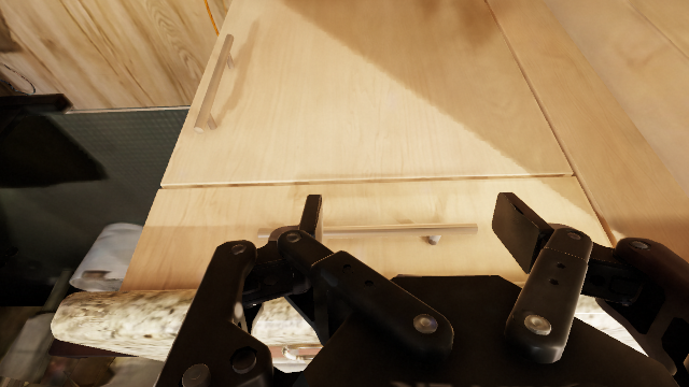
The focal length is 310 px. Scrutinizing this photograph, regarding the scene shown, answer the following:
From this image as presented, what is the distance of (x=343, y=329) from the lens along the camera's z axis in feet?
0.259

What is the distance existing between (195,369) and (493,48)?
1.815 feet

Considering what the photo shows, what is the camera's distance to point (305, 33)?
0.522 meters

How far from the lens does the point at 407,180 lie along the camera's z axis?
35.4cm

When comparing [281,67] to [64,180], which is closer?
[281,67]

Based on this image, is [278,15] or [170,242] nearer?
[170,242]

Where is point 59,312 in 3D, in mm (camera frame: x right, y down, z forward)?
(-228, 95, 251)

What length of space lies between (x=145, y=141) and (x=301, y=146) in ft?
3.899

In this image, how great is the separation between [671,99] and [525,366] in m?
0.435

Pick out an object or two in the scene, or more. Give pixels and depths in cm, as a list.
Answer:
- cabinet door (269, 80): 45.7 cm

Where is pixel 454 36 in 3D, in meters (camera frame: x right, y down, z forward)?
(0.177, -0.253, 0.503)

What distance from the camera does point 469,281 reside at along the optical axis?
0.308 feet

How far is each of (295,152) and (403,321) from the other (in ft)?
1.062

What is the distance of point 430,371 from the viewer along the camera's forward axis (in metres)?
0.068

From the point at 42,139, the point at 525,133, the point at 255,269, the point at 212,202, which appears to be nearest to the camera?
the point at 255,269

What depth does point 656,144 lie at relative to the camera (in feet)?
1.166

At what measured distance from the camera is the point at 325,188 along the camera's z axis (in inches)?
13.67

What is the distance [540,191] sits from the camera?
1.098ft
